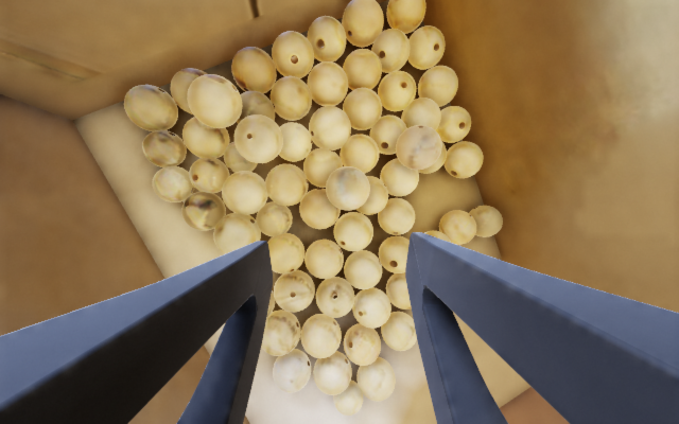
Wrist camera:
Looking at this photo, is the spot at x=107, y=13 farther from the camera than the large bead near x=340, y=307?
no
In this picture, how far from the camera is the spot at x=658, y=236? A rough figure will do. Don't use digits.
thirteen centimetres
Please give distance of the large bead near x=340, y=307 from the spot at x=174, y=208. A rough figure will do. Don't use digits.
fourteen centimetres
camera to the spot at x=389, y=196 distance pls
A rough figure will do. Don't use digits.
twenty-two centimetres
